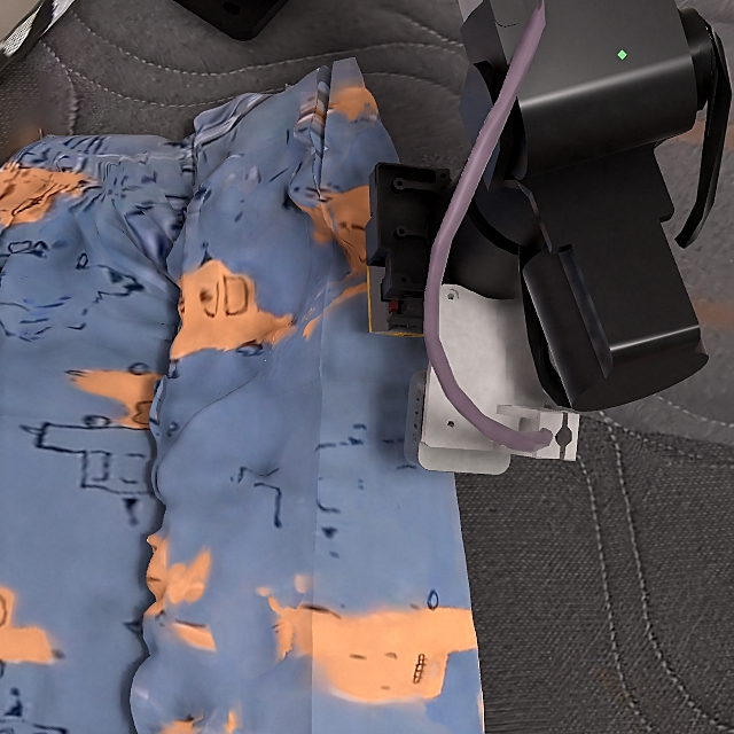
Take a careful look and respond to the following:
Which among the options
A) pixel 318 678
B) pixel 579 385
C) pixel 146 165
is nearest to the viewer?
pixel 579 385

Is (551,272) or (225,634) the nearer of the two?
(551,272)

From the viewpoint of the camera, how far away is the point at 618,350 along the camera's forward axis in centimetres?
83.9

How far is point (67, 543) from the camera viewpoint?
1.083 meters

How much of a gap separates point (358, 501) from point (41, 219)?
249 millimetres

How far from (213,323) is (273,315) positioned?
0.031m

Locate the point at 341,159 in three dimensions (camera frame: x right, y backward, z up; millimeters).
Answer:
(-12, -1076, 99)

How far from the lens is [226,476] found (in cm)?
105.3

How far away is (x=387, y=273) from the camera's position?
961 millimetres

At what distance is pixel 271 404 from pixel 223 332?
4.7cm

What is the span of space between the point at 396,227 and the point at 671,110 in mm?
183

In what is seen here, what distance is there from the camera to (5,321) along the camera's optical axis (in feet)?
3.713

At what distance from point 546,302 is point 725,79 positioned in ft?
0.368

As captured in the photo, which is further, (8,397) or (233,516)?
(8,397)

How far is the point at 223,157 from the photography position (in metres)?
1.134

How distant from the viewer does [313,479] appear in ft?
3.384

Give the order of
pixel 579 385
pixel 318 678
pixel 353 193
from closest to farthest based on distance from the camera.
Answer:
pixel 579 385 → pixel 318 678 → pixel 353 193

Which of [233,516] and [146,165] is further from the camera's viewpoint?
[146,165]

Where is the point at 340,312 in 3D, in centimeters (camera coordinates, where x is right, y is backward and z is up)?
(-1.3, -106.9, 2.6)

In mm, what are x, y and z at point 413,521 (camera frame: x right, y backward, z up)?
(21, -1029, -70)

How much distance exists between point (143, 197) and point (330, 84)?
122mm

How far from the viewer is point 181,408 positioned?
42.50 inches

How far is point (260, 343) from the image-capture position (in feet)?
3.585
